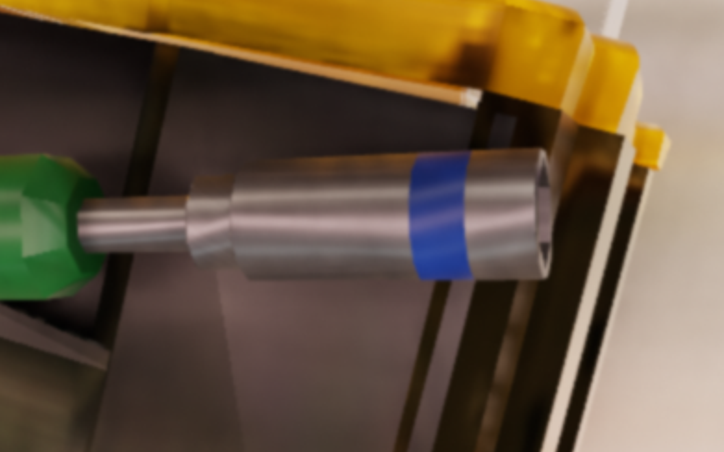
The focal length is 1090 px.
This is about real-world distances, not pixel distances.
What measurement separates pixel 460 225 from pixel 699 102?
0.343 metres

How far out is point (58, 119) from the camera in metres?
0.212

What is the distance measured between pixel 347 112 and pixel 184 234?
0.113ft

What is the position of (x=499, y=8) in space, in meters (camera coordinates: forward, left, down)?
(0.172, -0.021, -0.034)

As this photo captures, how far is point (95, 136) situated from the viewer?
0.210 meters

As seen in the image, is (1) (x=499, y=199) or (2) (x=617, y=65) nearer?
(1) (x=499, y=199)

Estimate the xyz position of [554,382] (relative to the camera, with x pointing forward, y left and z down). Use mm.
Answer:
(222, -38, 31)

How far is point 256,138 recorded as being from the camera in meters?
0.186

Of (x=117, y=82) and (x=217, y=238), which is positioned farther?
(x=117, y=82)

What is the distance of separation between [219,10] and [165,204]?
0.122ft

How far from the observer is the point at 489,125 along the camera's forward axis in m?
0.176

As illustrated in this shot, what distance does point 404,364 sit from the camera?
181 millimetres

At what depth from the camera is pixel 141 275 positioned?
193 millimetres

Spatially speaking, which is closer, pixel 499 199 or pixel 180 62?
pixel 499 199

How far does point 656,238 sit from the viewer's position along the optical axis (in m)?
0.474

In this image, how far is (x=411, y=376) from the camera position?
0.586 feet

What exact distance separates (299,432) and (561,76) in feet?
0.243

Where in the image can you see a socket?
(441, 217)
